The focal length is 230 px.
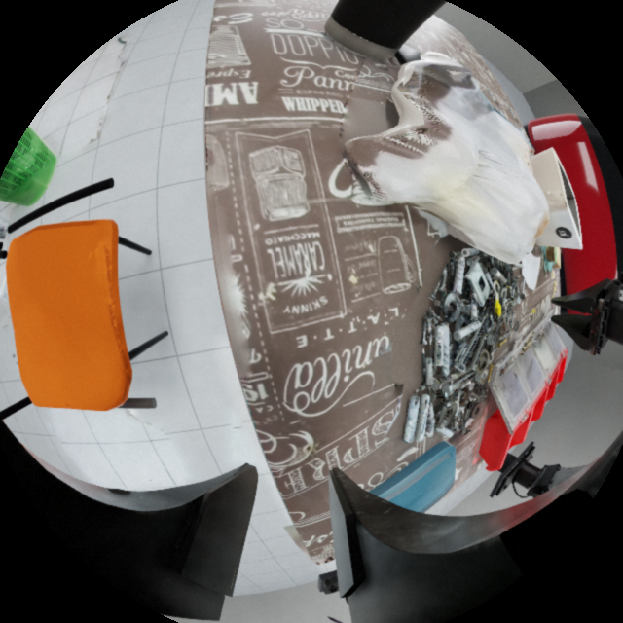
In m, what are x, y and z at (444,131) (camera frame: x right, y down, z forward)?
(0.093, -0.125, 0.109)

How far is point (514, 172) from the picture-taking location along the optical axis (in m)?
0.111

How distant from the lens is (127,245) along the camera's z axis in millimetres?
544

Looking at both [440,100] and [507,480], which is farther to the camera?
[507,480]

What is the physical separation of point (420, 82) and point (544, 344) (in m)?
0.456

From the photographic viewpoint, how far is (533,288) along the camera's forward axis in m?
0.260

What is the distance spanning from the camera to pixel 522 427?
227 millimetres

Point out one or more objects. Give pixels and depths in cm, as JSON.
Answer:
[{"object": "plastic bag", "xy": [442, 139], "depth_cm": 11.1}, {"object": "red organizer box", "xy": [514, 411], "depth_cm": 20.9}, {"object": "orange chair", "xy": [49, 328], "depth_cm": 29.4}]

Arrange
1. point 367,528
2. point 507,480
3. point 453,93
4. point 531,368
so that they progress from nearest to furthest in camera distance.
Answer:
1. point 367,528
2. point 453,93
3. point 531,368
4. point 507,480

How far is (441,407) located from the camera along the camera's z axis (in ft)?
0.616

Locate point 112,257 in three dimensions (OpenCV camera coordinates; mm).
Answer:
(-414, -112, 352)

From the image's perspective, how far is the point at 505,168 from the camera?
0.114 m

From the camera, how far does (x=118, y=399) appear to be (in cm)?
36.9

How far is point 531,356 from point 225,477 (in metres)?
0.441

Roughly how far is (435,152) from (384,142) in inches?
1.45

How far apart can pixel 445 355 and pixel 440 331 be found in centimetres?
2.7

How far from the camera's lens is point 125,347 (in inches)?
15.14

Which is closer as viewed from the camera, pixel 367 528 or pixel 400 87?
pixel 367 528
